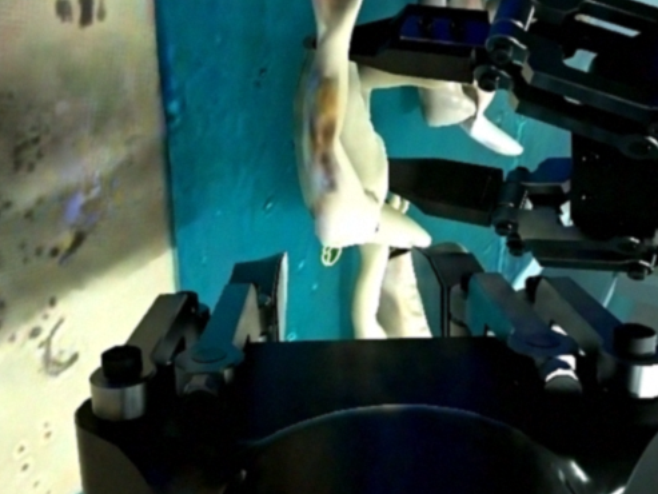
depth reading for the point at x=44, y=63: 172mm
farther object (the point at x=421, y=307 | the point at x=135, y=122): the point at x=421, y=307
closer to camera (the point at x=475, y=419 vs the point at x=410, y=11): the point at x=475, y=419
the point at x=72, y=111 observed depth: 184mm
